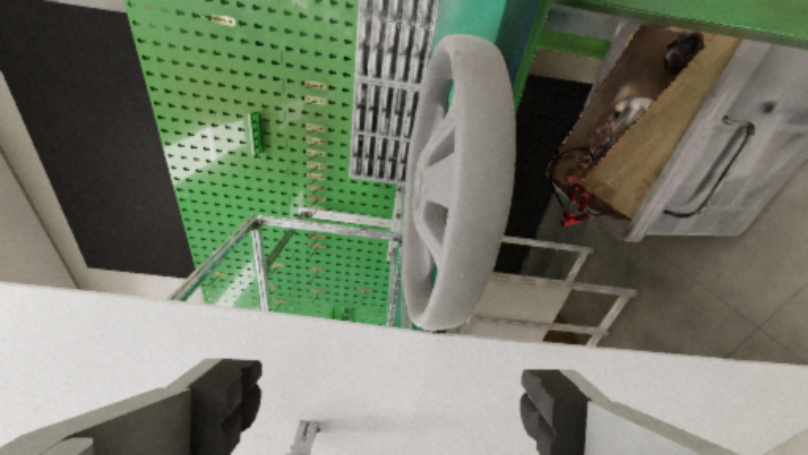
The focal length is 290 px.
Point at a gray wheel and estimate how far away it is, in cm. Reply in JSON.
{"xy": [474, 135], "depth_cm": 17.7}
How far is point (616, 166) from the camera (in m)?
0.629
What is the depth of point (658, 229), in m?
0.695
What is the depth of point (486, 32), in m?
0.275
